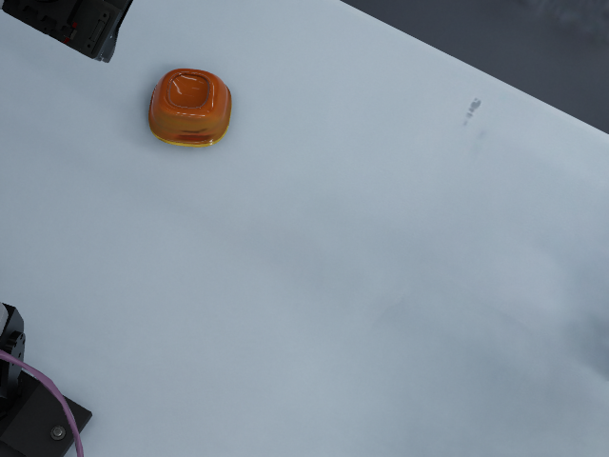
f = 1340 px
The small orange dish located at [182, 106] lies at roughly 5 ft from the camera.
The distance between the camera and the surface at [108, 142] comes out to 5 ft.
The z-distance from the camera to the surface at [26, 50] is 5 ft.
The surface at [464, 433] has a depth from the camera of 5 ft.
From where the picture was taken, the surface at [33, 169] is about 5 ft away.
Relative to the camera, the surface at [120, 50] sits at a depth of 5 ft.
